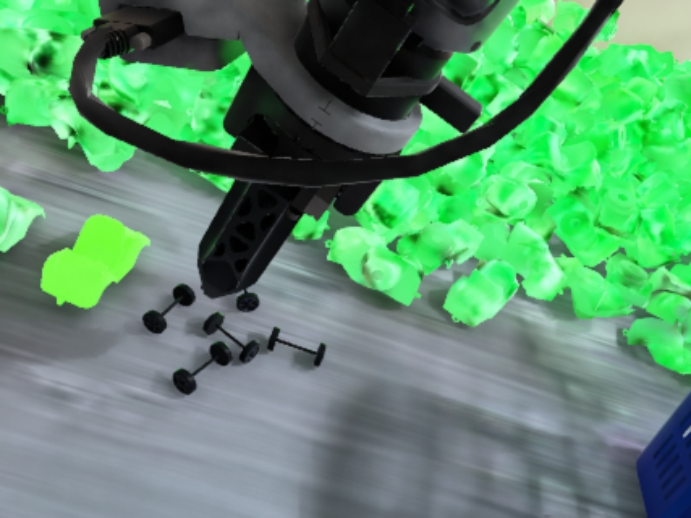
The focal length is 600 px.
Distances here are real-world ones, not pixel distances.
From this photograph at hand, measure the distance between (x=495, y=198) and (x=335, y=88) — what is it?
23.6 cm

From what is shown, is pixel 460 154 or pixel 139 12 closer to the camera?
pixel 460 154

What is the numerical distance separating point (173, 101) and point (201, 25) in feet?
0.685

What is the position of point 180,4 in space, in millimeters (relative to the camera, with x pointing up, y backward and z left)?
(83, -196, 54)

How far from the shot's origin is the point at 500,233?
403mm

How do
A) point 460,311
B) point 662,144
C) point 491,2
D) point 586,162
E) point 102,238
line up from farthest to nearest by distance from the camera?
point 662,144 > point 586,162 > point 460,311 > point 102,238 > point 491,2

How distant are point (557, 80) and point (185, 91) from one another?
285 mm

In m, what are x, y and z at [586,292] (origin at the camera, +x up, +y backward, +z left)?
(-0.022, -0.396, -0.156)

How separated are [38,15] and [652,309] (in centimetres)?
46.4

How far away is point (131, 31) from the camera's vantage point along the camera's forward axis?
0.185 metres

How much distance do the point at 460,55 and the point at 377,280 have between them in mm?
168

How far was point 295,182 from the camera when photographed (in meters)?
0.123

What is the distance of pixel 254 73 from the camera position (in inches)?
8.23

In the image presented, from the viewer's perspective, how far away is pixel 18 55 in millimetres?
362

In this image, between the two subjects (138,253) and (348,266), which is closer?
(138,253)

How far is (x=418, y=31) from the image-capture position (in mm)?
182

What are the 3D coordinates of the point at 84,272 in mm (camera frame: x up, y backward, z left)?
(-7, -282, 123)

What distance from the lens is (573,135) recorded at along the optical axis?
0.527 metres

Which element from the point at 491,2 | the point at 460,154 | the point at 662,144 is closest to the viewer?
the point at 460,154

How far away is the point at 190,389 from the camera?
0.867 ft

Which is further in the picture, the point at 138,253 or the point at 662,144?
the point at 662,144

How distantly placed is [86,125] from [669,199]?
42.2 cm

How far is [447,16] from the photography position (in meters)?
0.177
